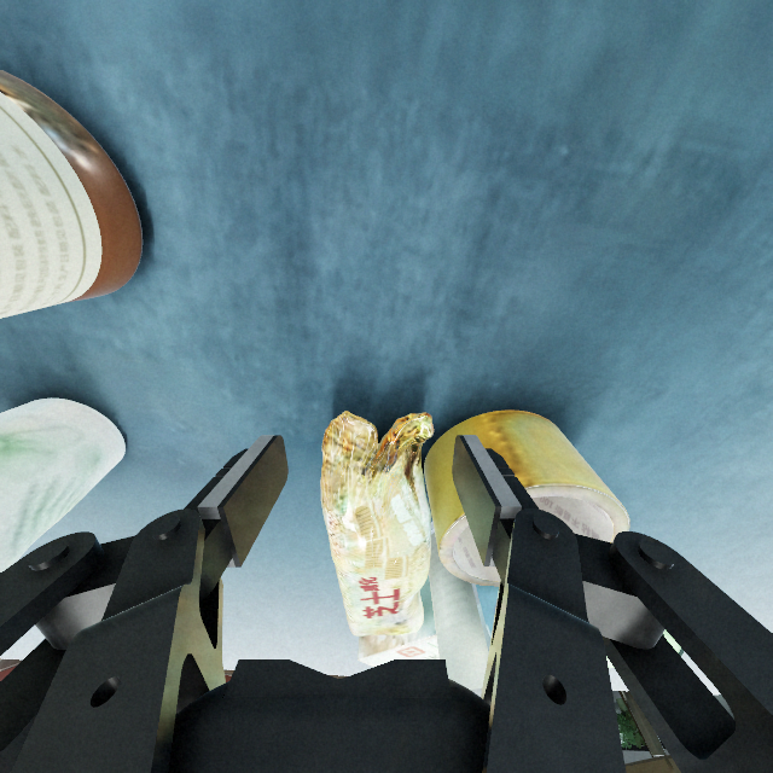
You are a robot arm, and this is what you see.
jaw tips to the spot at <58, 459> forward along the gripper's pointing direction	1.9 cm.
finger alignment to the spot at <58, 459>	15.5 cm left and 1.6 cm down.
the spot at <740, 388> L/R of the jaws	Right.
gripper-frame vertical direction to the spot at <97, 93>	Up.
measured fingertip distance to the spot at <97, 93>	15.6 cm.
